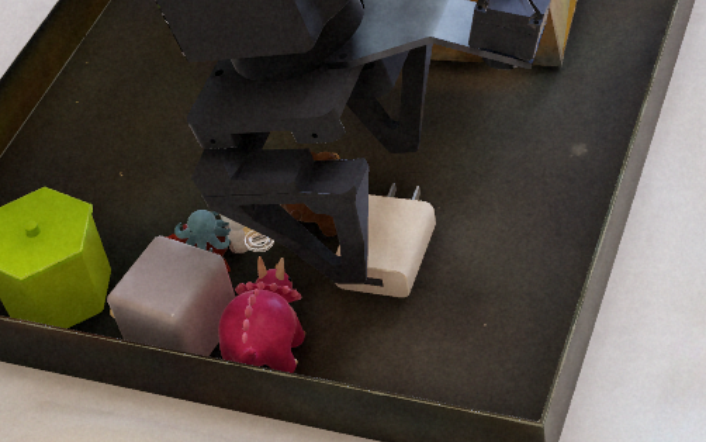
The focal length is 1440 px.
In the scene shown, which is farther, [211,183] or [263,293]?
[263,293]

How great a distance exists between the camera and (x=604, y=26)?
74.3 cm

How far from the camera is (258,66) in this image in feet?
1.823

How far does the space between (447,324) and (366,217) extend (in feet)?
0.242

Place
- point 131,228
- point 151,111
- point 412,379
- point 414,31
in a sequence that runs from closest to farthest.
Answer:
point 414,31 → point 412,379 → point 131,228 → point 151,111

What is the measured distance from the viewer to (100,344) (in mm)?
606

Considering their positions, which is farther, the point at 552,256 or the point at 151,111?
the point at 151,111

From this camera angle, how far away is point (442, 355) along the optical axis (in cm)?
61.0

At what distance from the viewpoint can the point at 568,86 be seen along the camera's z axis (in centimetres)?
71.5

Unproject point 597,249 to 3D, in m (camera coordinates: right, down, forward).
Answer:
(0.101, 0.012, 0.595)

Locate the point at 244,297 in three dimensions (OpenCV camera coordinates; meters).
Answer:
(-0.046, 0.033, 0.609)

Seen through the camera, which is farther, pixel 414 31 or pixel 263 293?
pixel 263 293

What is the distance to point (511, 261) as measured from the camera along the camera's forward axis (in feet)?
2.103

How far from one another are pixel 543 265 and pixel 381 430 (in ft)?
0.370

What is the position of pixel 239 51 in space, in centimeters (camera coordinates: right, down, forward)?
(-4.2, -6.3, 53.9)

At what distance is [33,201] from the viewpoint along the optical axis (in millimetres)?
652

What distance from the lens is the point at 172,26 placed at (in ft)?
1.771

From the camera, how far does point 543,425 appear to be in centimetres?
53.9

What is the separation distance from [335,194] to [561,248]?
142mm

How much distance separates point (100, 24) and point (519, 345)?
0.338m

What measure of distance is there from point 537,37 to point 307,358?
0.180m

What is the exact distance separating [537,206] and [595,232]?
31mm

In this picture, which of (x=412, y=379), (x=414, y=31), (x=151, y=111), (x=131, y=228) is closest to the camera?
(x=414, y=31)
